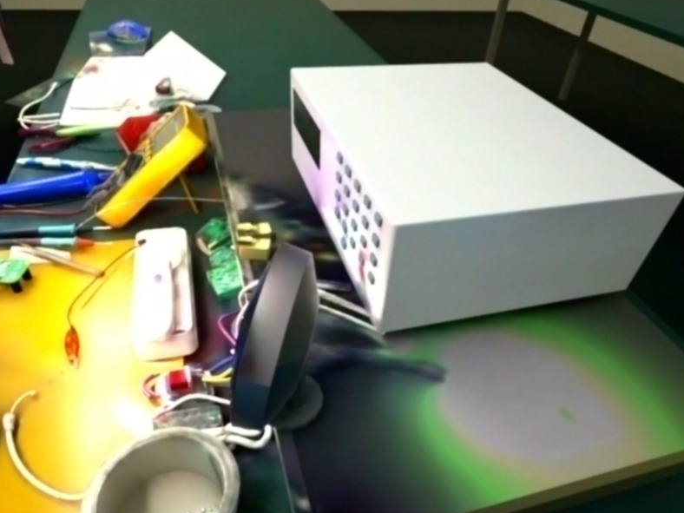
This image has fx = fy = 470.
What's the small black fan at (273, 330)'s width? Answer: 44 mm or so.
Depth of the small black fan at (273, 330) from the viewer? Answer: About 247 mm from the camera.
